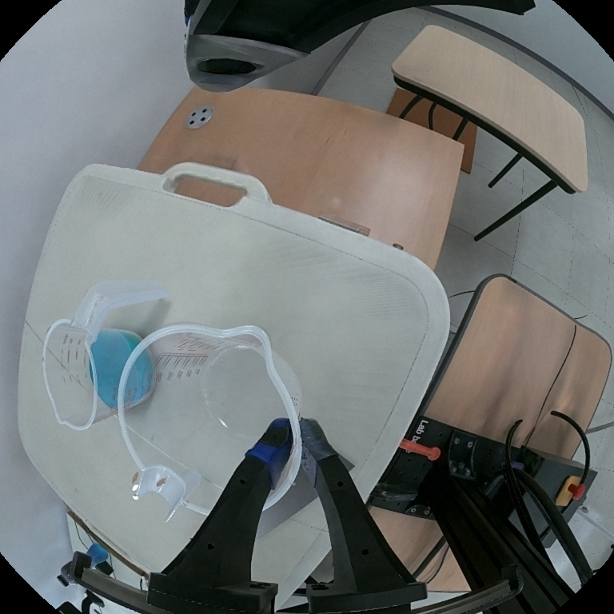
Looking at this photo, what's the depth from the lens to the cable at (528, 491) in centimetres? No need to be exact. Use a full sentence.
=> In this image, the depth of the cable at (528, 491) is roughly 22 centimeters.
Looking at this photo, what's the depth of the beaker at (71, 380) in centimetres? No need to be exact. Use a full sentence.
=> In this image, the depth of the beaker at (71, 380) is roughly 18 centimeters.
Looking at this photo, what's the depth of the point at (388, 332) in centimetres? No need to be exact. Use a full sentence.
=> In this image, the depth of the point at (388, 332) is roughly 21 centimeters.
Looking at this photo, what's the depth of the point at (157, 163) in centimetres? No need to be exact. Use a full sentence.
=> In this image, the depth of the point at (157, 163) is roughly 51 centimeters.
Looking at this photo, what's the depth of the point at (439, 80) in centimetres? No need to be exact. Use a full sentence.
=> In this image, the depth of the point at (439, 80) is roughly 48 centimeters.
